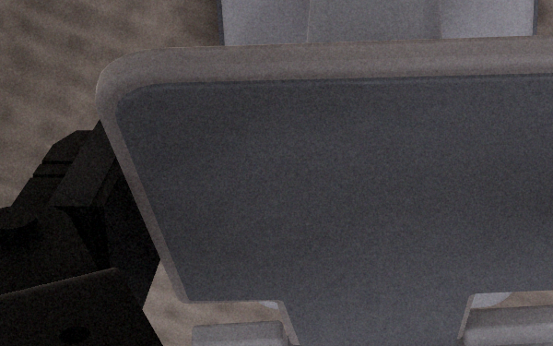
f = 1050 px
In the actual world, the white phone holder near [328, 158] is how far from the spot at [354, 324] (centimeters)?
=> About 5.7 cm
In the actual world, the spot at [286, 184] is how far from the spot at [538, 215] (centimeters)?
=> About 3.5 cm
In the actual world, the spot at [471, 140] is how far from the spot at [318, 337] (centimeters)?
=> About 6.8 cm
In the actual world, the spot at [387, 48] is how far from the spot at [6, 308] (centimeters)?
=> About 4.6 cm
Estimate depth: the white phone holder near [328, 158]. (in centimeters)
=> About 12.4 cm
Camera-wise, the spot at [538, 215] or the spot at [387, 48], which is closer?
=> The spot at [387, 48]
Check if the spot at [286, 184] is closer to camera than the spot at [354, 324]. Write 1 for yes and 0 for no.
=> 1
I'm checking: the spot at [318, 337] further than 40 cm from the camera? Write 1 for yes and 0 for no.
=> 0
